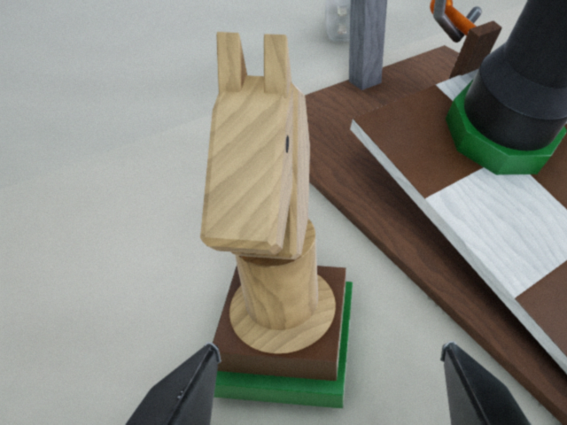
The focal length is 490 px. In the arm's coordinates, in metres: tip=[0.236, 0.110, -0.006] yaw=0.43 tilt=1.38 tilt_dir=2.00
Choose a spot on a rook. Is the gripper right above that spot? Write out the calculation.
Rook: pixel (560, 41)
Spot straight below the gripper: below the image
Offset right in the image ≈ 0.071 m
Offset up in the image ≈ 0.097 m
Image right, in the arm's axes = (cos(yaw), sin(yaw)) = (cos(0.43), sin(0.43)) = (0.909, 0.417)
Image up, in the arm's axes = (-sin(yaw), cos(yaw)) = (-0.417, 0.909)
Move = offset right × image right + offset up × image up = 0.071 × (0.909, 0.417) + 0.097 × (-0.417, 0.909) = (0.024, 0.118) m
Target = tip + move = (0.236, 0.110) + (0.024, 0.118) = (0.260, 0.228) m
Length of the move = √(0.024² + 0.118²) = 0.120 m
Lined up (within 0.02 m)? 0.120 ≥ 0.02, so no
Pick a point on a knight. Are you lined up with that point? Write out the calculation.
Knight: pixel (279, 243)
Spot straight below the gripper: below the image
Offset right in the image ≈ -0.013 m
Offset up in the image ≈ 0.017 m
Image right, in the arm's axes = (cos(yaw), sin(yaw)) = (cos(0.43), sin(0.43)) = (0.909, 0.417)
Image up, in the arm's axes = (-sin(yaw), cos(yaw)) = (-0.417, 0.909)
Move = offset right × image right + offset up × image up = -0.013 × (0.909, 0.417) + 0.017 × (-0.417, 0.909) = (-0.019, 0.010) m
Target = tip + move = (0.236, 0.110) + (-0.019, 0.010) = (0.217, 0.120) m
Length of the move = √((-0.019)² + 0.010²) = 0.021 m
Lined up (within 0.02 m)? 0.021 ≥ 0.02, so no
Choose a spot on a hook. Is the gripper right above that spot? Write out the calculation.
Hook: pixel (457, 35)
Spot straight below the gripper: below the image
Offset right in the image ≈ 0.056 m
Offset up in the image ≈ 0.170 m
Image right, in the arm's axes = (cos(yaw), sin(yaw)) = (cos(0.43), sin(0.43)) = (0.909, 0.417)
Image up, in the arm's axes = (-sin(yaw), cos(yaw)) = (-0.417, 0.909)
Move = offset right × image right + offset up × image up = 0.056 × (0.909, 0.417) + 0.170 × (-0.417, 0.909) = (-0.020, 0.178) m
Target = tip + move = (0.236, 0.110) + (-0.020, 0.178) = (0.216, 0.288) m
Length of the move = √((-0.020)² + 0.178²) = 0.179 m
Lined up (within 0.02 m)? 0.179 ≥ 0.02, so no
